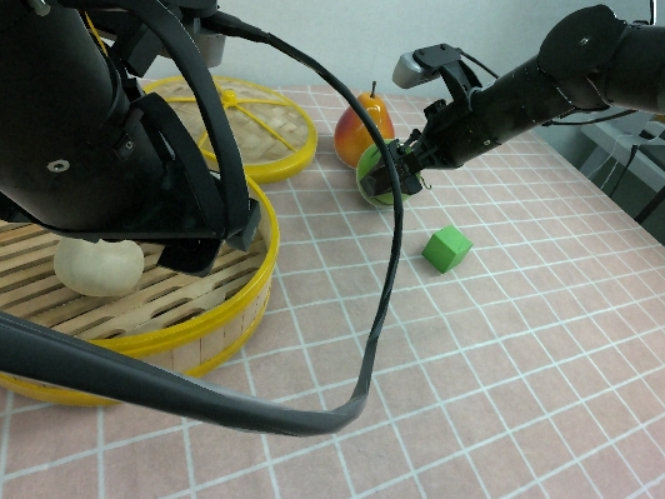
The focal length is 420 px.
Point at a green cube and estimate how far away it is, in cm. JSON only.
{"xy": [441, 253], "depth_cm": 44.8}
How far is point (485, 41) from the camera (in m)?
0.760
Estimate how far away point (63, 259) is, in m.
0.265
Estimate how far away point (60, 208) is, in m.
0.155
